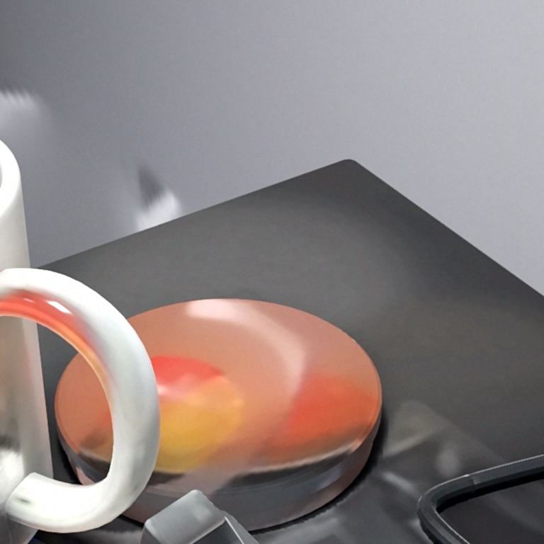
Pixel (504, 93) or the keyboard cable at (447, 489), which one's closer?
the keyboard cable at (447, 489)
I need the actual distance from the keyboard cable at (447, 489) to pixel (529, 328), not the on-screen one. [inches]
3.3 in
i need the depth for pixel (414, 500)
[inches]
17.8 in
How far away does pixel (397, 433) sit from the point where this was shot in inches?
18.7 in
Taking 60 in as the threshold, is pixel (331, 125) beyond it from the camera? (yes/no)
no
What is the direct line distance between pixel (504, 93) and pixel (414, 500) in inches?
6.0 in
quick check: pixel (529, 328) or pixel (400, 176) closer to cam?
pixel (529, 328)
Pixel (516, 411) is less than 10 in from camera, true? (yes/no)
no
